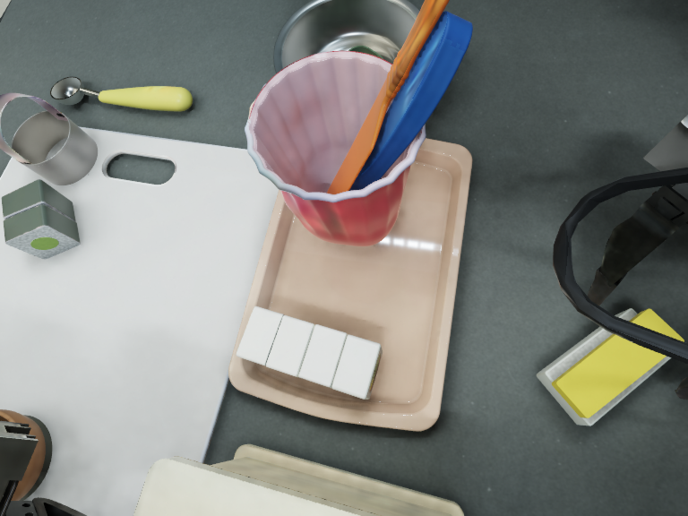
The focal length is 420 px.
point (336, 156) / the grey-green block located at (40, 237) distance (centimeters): 23.9
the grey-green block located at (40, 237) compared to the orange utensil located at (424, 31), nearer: orange utensil
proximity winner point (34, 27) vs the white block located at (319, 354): white block located at (319, 354)
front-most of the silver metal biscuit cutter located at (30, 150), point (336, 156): point (336, 156)
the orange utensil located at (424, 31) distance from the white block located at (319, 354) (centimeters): 18.4
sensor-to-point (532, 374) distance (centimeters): 28.1
